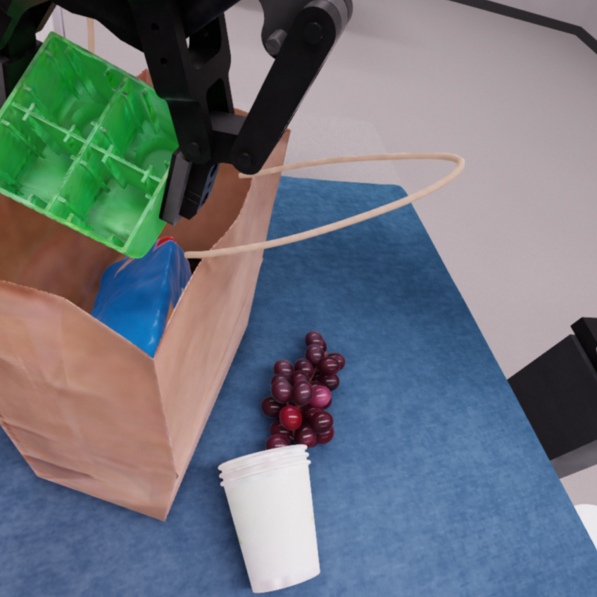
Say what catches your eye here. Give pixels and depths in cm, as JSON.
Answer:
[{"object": "green plastic container", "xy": [72, 134], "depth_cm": 16.8}, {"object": "white paper cup", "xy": [274, 543], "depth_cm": 32.8}, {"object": "dark red grapes", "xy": [301, 384], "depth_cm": 41.6}]

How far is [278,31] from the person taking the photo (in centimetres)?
12.7

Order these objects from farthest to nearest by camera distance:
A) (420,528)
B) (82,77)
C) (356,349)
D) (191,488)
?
(356,349) > (420,528) > (191,488) > (82,77)

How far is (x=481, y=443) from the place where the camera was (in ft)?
1.62

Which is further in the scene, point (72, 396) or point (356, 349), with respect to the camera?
point (356, 349)

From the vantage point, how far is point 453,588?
0.40 m

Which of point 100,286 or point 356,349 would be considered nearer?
point 100,286

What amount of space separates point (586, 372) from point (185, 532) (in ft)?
1.84

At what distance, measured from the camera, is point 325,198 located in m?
0.68

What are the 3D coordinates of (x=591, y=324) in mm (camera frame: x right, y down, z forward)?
(421, 38, 634)

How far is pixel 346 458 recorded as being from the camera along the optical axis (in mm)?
441

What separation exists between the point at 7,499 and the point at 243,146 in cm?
35.3

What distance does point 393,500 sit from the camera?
1.408 ft

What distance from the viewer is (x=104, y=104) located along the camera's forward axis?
203 mm

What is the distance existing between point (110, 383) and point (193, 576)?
0.22 m

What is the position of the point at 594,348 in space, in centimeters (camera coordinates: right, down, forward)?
(41.4, 6.9, 61.8)

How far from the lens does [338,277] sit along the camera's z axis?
0.58 metres

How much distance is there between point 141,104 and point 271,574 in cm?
31.4
